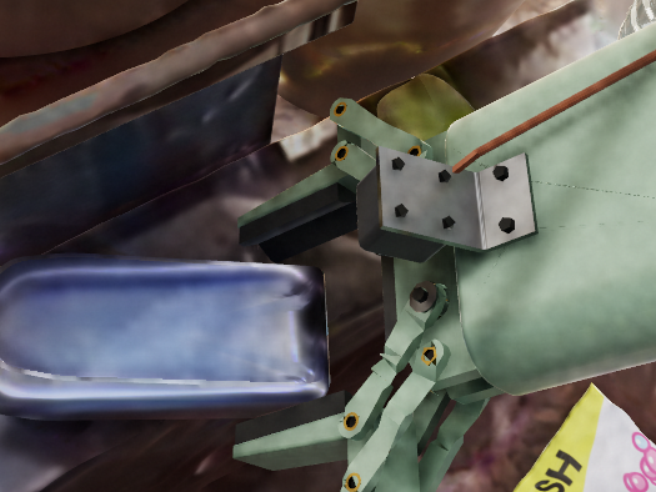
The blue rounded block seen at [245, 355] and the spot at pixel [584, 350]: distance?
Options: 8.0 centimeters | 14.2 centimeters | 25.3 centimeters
14.2 centimeters
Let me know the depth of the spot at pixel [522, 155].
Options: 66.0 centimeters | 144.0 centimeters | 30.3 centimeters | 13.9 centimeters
30.3 centimeters
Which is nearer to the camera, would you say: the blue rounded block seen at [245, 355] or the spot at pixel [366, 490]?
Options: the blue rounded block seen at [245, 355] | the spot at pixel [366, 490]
the spot at pixel [366, 490]
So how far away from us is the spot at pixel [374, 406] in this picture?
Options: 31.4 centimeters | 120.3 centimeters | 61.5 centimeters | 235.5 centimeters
31.4 centimeters
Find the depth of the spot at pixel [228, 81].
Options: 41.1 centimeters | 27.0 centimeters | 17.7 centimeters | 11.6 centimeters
41.1 centimeters
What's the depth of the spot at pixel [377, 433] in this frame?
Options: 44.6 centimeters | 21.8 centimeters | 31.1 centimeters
31.1 centimeters
